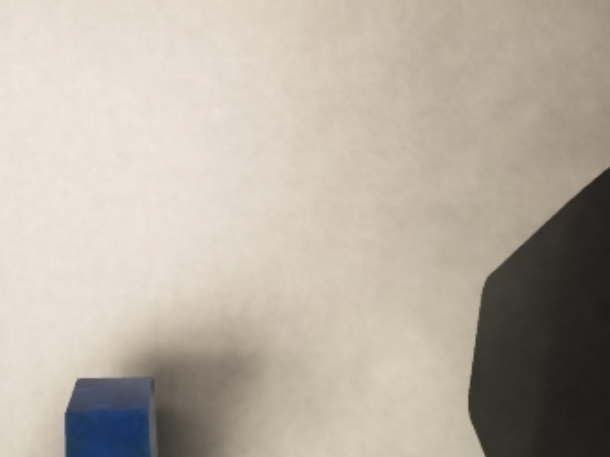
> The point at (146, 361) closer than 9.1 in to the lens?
Yes.
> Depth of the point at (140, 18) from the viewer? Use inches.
5.6 in.
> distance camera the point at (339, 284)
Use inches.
5.3 in.
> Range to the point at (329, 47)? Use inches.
5.7 in.
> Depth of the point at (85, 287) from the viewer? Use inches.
5.1 in.
